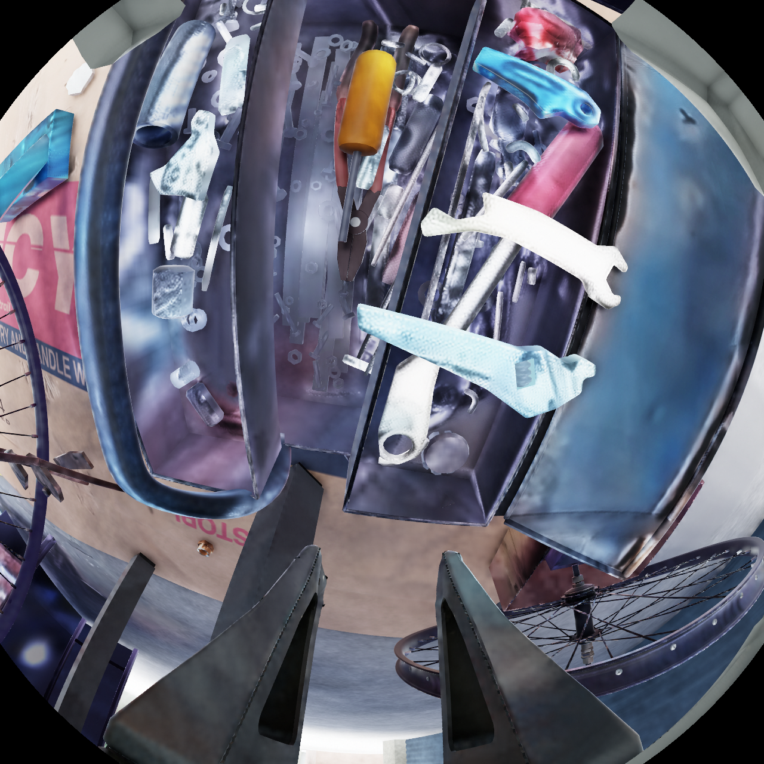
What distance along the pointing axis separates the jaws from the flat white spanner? 7.9cm
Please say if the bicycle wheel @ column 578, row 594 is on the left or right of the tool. right
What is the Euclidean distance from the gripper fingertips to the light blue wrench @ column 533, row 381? 11.0cm
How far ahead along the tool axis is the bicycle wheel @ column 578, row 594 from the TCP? 11.3cm
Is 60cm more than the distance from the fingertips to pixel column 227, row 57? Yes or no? yes
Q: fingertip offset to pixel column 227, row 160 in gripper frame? left 9.6cm, up 15.5cm, forward 12.1cm
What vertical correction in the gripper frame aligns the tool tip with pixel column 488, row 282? up 7.6cm
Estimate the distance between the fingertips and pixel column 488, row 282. 12.3cm
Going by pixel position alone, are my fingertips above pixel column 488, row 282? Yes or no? no
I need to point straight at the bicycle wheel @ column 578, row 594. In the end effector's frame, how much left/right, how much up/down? right 24.8cm, down 27.5cm
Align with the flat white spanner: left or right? right
